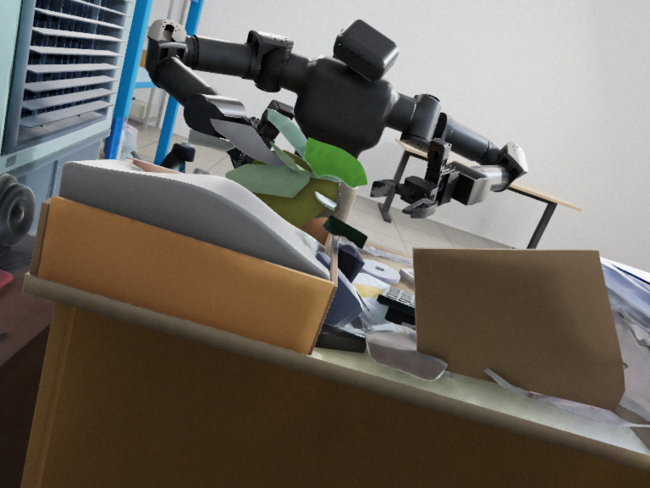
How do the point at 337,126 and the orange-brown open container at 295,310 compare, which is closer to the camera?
Looks like the orange-brown open container at 295,310.
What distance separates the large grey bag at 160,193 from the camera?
Approximately 58.4 cm.
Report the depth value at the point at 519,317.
The depth is 62.6 cm.
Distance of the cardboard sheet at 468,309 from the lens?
It's about 61.9 cm away.
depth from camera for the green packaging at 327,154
It's 76.0 cm away.
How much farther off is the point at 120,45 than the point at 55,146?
Something like 37.9 cm.
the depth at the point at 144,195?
Approximately 58.5 cm.
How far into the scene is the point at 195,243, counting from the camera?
The point at 195,243 sits about 59.2 cm away.
